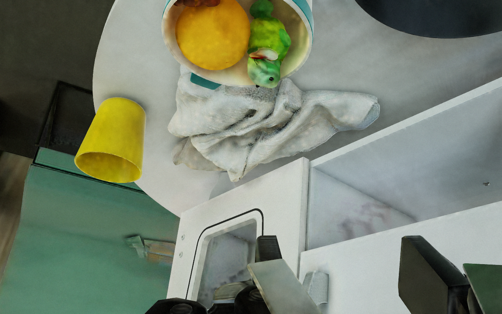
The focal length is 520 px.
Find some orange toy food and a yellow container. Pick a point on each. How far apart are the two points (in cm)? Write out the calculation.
Orange toy food: at (219, 26), depth ≈ 41.9 cm
Yellow container: at (104, 160), depth ≈ 63.2 cm
Difference in the image plane ≈ 18.9 cm
Depth difference = 63.2 - 41.9 = 21.3 cm
Distance = sqrt(difference in the image plane^2 + depth difference^2) = sqrt(18.9^2 + 21.3^2) = 28.5 cm
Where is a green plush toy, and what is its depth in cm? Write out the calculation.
Location: (266, 35)
Opposite edges: (266, 87), (271, 3)
Apparent span = sqrt((271 - 266)^2 + (87 - 3)^2) = 84 px
Real span ≈ 7.3 cm
Distance = focal length * real span / apparent span = 520 * 7.3 / 84 = 45.2 cm
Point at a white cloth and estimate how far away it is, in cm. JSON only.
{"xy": [234, 113], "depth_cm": 53.8}
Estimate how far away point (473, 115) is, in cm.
45.3
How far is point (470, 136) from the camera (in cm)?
48.2
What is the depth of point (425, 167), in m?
0.542
